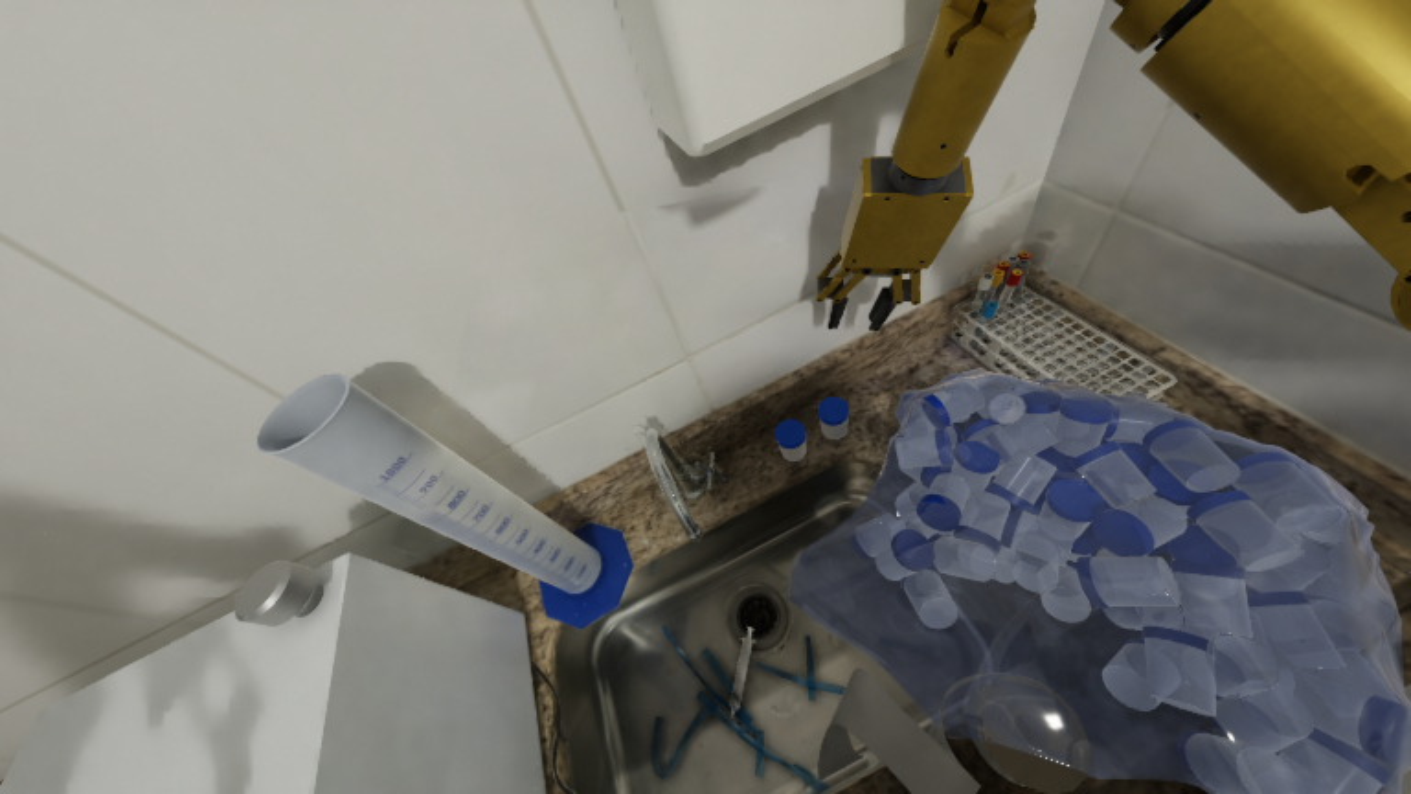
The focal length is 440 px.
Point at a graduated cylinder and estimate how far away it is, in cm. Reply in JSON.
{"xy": [428, 489], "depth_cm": 37.8}
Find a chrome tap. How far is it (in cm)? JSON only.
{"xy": [688, 526], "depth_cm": 47.4}
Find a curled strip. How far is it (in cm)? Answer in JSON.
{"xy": [906, 754], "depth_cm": 42.7}
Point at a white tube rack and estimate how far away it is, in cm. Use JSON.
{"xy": [1105, 350], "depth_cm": 58.6}
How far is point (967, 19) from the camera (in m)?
0.243
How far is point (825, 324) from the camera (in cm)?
64.4
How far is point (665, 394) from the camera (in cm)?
61.6
